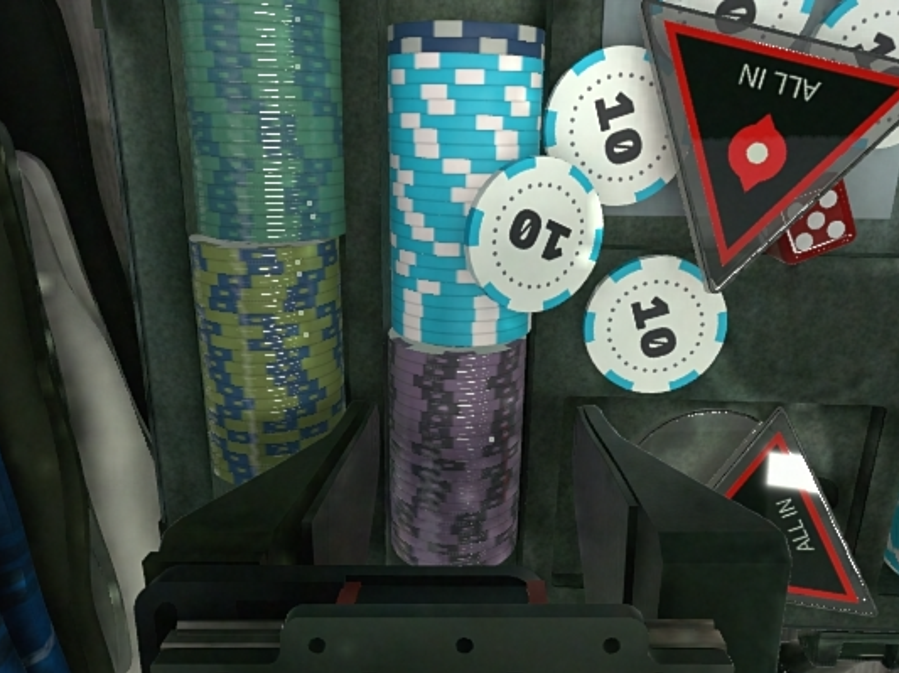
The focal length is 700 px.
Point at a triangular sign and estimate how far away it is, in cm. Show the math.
Pixel: (798, 134)
Opposite edges: (737, 276), (796, 33)
Size in pixels = √((796 - 737)² + (276 - 33)²) = 250 px
Physical size ≈ 5.6 cm
Depth = focal length · physical size / size in pixels = 700 · 5.6 / 250 = 15.7 cm
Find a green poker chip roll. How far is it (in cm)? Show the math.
Pixel: (240, 123)
Opposite edges: (189, 122), (342, 118)
Size in pixels = √((342 - 189)² + (122 - 118)²) = 153 px
Physical size ≈ 3.6 cm
Depth = focal length · physical size / size in pixels = 700 · 3.6 / 153 = 16.5 cm
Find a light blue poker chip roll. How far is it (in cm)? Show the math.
Pixel: (429, 287)
Opposite edges: (466, 20), (466, 347)
Size in pixels = 347 - 20 = 327 px
Physical size ≈ 7.7 cm
Depth = focal length · physical size / size in pixels = 700 · 7.7 / 327 = 16.5 cm
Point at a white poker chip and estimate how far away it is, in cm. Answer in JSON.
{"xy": [628, 311], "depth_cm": 19.1}
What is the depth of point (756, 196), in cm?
16.3
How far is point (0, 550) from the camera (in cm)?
16.8
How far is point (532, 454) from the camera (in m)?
0.21
